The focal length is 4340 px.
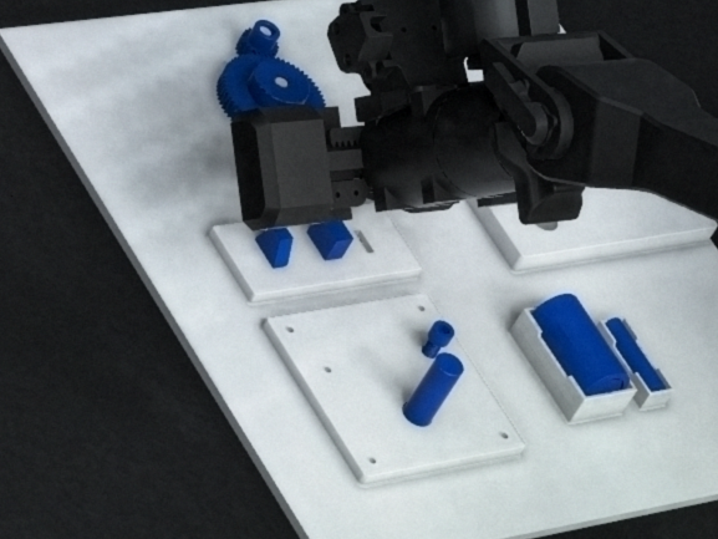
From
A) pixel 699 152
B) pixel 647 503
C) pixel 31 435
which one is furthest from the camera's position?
pixel 647 503

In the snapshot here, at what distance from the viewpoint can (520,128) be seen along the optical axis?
83.41 inches

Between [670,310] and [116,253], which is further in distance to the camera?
[670,310]

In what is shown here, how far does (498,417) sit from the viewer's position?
2.320m

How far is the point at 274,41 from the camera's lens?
2.440 metres

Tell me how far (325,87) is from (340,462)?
0.287 m

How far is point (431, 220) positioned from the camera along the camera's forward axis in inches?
95.29

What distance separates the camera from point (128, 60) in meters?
2.405

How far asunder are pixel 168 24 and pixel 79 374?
287 mm

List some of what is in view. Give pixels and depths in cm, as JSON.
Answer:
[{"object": "large blue peg", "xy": [417, 412], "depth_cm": 228.5}, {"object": "blue block", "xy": [340, 237], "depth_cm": 234.0}, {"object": "large blue cylinder", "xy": [592, 361], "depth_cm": 234.8}, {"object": "thin blue cylinder", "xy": [652, 380], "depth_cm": 238.5}]

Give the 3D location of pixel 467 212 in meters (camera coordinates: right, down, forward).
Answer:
(0.061, -0.032, 2.439)

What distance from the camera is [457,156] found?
218.7cm

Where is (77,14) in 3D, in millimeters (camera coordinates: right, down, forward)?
(-157, -143, 2424)

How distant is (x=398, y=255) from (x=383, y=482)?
6.50 inches

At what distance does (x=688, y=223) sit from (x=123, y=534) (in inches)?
18.69

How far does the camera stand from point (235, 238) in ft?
7.643

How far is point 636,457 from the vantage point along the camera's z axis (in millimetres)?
2358

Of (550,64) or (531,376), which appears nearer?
(550,64)
